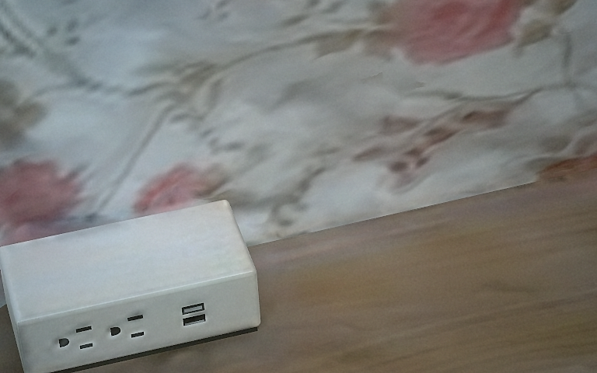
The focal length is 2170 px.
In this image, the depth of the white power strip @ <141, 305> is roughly 123 centimetres.
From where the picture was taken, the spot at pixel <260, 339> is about 126 centimetres away.
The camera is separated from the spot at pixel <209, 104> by 124 centimetres.
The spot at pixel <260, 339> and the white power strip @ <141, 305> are 8 centimetres apart.
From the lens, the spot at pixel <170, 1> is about 117 centimetres away.
